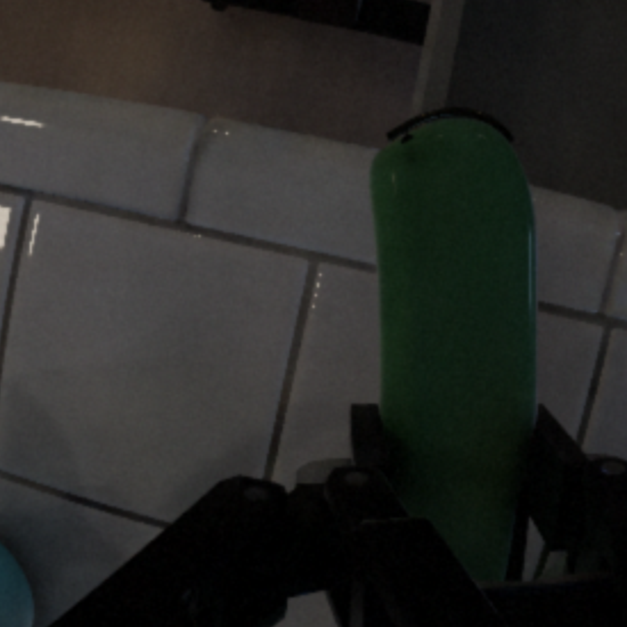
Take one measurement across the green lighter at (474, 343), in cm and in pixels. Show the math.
True size ≈ 3.6 cm
Edges: (378, 348), (538, 341)
Apparent size = √((538 - 378)² + (348 - 341)²) = 160 px
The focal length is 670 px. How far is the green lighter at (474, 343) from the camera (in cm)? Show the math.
Depth = focal length · true size / apparent size = 670 · 3.6 / 160 = 15.1 cm
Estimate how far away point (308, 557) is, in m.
0.113
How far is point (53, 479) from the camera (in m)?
0.240
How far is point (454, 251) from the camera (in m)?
0.142
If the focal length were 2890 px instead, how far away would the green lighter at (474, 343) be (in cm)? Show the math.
Depth = focal length · true size / apparent size = 2890 · 3.6 / 160 = 65.0 cm
